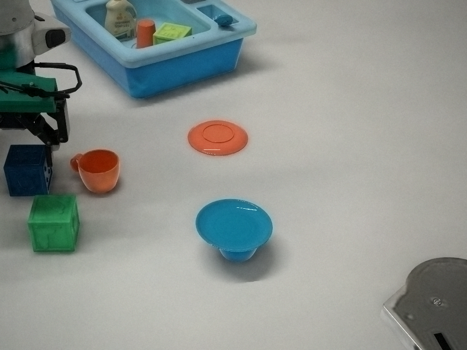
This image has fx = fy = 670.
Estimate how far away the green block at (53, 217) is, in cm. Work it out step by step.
Actual size ~ 7.4 cm
Edges: (53, 195), (54, 251)
Size in the image = sqrt((54 - 53)**2 + (251 - 195)**2) = 56 px
Depth = focal length * actual size / size in the image = 670 * 7.4 / 56 = 88.5 cm
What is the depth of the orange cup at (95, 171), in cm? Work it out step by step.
Actual size ~ 6.4 cm
Edges: (95, 150), (95, 192)
Size in the image = 192 - 150 = 42 px
Depth = focal length * actual size / size in the image = 670 * 6.4 / 42 = 102.1 cm
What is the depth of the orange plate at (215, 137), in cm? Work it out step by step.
Actual size ~ 9.8 cm
Edges: (187, 137), (247, 137)
Size in the image = 247 - 187 = 60 px
Depth = focal length * actual size / size in the image = 670 * 9.8 / 60 = 109.4 cm
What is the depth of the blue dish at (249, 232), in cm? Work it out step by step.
Actual size ~ 9.9 cm
Edges: (195, 225), (272, 225)
Size in the image = 272 - 195 = 77 px
Depth = focal length * actual size / size in the image = 670 * 9.9 / 77 = 86.1 cm
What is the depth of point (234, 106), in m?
1.16
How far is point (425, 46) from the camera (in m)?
1.36
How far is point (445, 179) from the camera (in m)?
1.02
